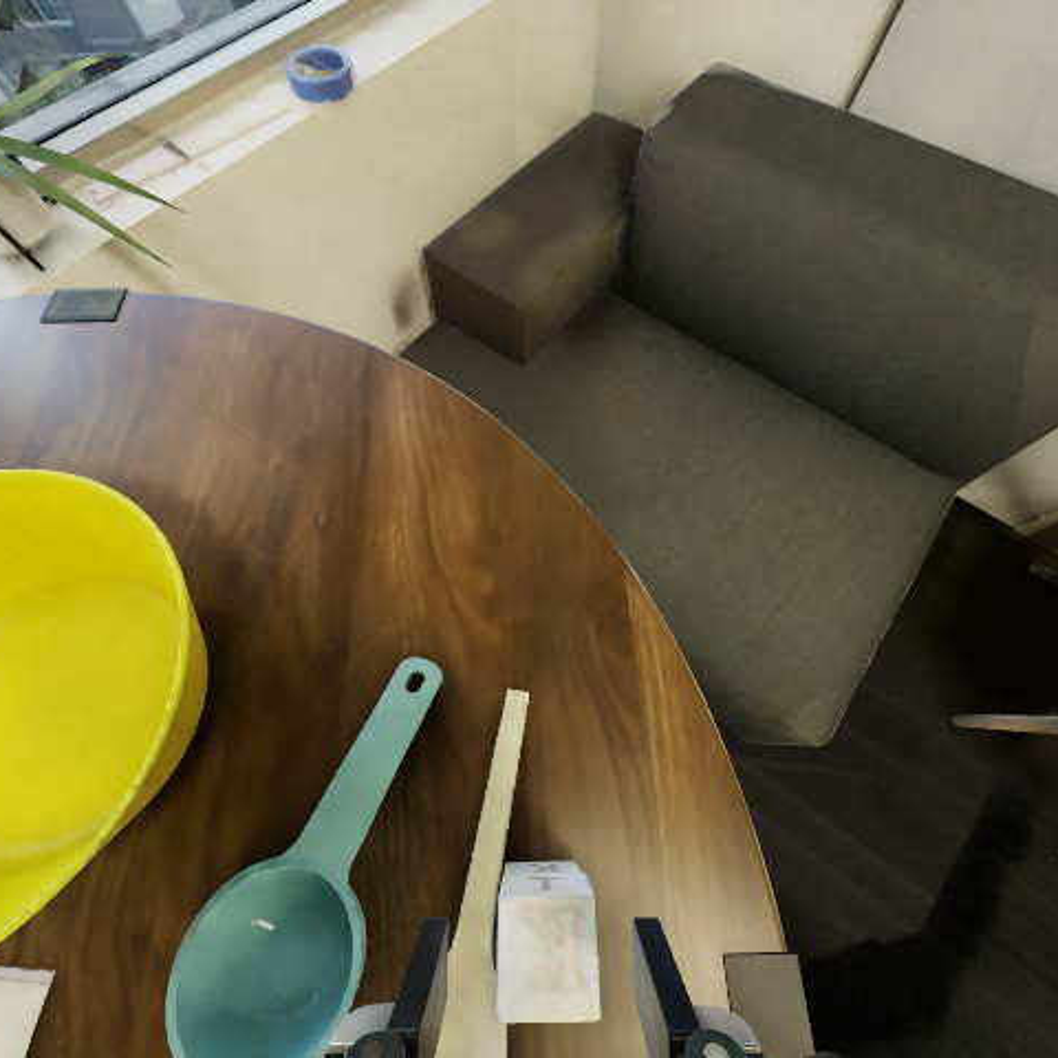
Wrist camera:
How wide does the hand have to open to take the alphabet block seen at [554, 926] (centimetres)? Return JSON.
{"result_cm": 3.0}
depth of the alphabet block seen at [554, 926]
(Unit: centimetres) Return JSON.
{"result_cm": 15.0}
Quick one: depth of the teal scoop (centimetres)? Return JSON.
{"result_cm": 19.5}
